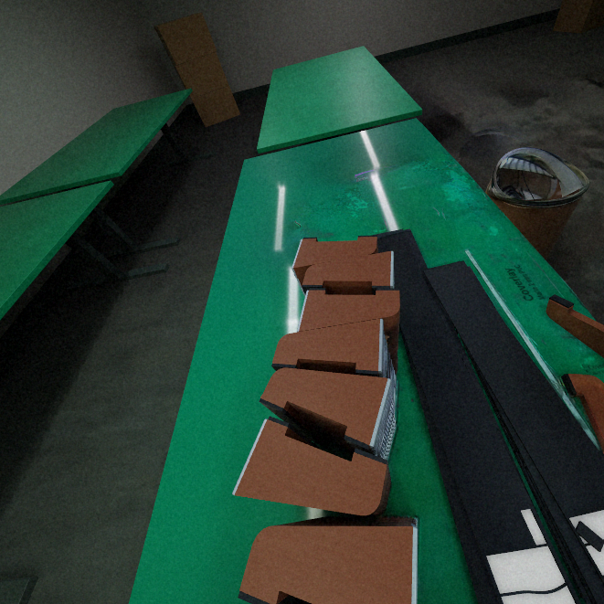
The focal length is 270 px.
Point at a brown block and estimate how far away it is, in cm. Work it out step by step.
Location: (350, 404)
Endpoints: (267, 385), (382, 415)
Size in pixels = sqrt((382 - 267)^2 + (415 - 385)^2) = 119 px
Real size ≈ 15.6 cm
Distance = focal length * real size / size in pixels = 270 * 15.6 / 119 = 35.4 cm
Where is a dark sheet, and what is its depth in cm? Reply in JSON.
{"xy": [555, 512], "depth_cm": 38.7}
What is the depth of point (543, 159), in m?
1.226
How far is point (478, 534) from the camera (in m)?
0.387
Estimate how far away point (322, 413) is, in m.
0.332
